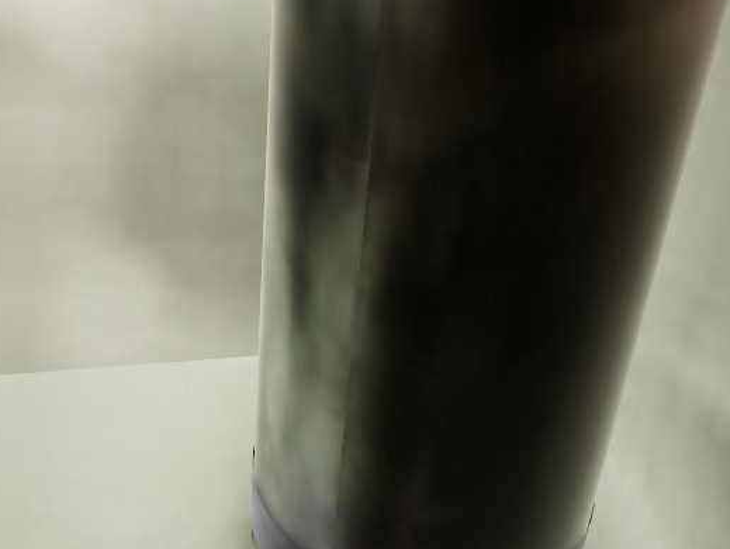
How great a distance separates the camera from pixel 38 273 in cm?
26.8

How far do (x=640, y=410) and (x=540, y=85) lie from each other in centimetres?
13.1

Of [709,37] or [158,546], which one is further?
[158,546]

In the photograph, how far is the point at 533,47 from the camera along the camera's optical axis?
14.5 cm

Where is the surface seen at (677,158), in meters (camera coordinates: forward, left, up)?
(0.169, -0.046, 0.017)

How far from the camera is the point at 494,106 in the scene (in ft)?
0.49

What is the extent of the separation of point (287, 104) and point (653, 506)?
13.9 cm

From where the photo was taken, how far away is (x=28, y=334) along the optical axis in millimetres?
277

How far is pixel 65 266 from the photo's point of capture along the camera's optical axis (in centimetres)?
26.9

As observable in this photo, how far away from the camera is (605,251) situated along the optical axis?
0.549 ft

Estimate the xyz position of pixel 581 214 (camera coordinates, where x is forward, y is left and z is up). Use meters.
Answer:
(0.161, -0.031, 0.008)

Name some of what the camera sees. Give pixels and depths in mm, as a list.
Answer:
- black flask [417,130]: 154 mm

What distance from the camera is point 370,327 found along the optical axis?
0.570ft

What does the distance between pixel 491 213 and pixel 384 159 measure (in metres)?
0.02

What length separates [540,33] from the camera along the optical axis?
14.4 cm

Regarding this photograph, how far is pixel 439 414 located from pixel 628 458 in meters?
0.10

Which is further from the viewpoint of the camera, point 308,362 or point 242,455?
point 242,455

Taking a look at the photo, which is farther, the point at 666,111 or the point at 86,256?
the point at 86,256
